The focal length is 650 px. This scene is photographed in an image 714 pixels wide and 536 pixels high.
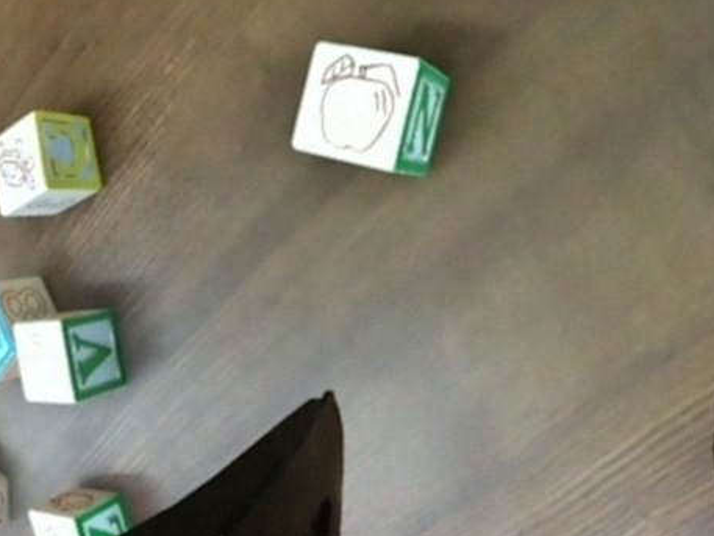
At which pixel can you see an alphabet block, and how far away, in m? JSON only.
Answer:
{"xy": [357, 89], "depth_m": 0.164}

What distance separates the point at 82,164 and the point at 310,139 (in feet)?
0.363

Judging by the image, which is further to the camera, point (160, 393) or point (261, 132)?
point (160, 393)

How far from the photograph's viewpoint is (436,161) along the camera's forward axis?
0.617 ft

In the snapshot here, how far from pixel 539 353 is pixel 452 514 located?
0.061 meters

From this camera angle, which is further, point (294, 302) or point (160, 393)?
point (160, 393)

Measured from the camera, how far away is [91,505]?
0.784 feet

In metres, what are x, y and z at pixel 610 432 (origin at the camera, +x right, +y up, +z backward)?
(0.072, -0.049, -0.175)

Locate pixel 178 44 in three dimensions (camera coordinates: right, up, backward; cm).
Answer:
(-6.7, 7.8, -22.1)

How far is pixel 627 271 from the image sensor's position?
0.556 feet

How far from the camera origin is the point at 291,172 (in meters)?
0.207

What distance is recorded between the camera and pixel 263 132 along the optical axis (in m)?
0.210

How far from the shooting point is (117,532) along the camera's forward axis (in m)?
0.246

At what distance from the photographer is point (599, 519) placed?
0.587 feet

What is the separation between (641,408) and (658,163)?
0.071 metres

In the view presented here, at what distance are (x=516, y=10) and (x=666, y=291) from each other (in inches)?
3.62

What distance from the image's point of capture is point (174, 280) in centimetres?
22.9
